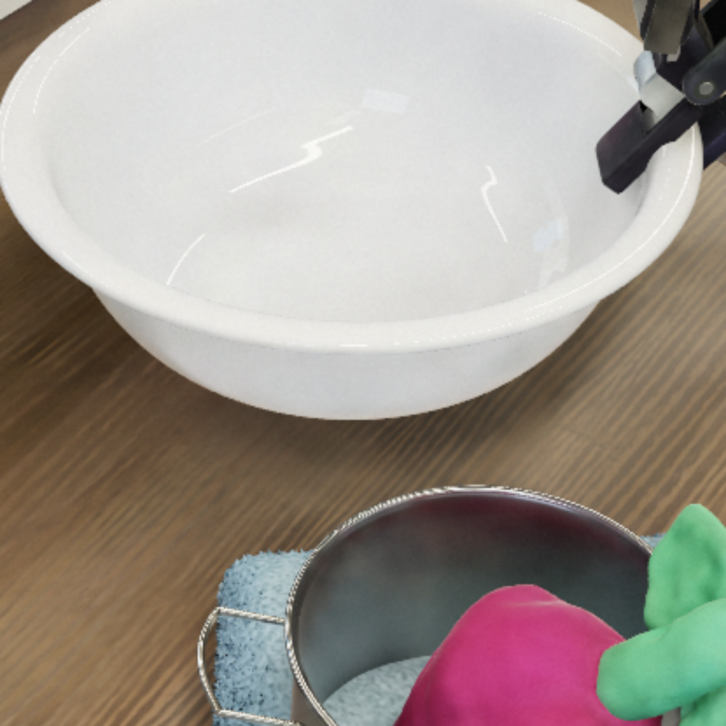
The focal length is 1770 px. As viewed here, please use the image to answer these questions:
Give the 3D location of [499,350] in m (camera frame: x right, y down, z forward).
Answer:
(0.038, -0.003, 0.491)

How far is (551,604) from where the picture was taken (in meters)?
0.404

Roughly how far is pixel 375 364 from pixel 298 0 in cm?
17.9

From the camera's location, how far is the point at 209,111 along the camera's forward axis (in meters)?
0.611

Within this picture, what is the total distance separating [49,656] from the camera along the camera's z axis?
496 millimetres

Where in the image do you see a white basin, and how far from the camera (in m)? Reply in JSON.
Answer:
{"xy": [314, 191], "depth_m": 0.617}

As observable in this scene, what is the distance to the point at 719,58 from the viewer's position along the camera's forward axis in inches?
20.05

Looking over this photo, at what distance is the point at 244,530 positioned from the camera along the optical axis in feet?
1.767

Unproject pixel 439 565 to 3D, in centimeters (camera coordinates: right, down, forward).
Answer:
(1.9, 5.1, 44.1)

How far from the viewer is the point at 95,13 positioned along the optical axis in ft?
1.895

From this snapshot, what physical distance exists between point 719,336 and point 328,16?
176 millimetres

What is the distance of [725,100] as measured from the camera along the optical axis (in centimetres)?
54.0

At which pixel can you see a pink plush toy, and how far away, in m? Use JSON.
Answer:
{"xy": [488, 688], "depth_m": 0.387}

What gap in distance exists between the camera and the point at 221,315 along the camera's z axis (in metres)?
0.463
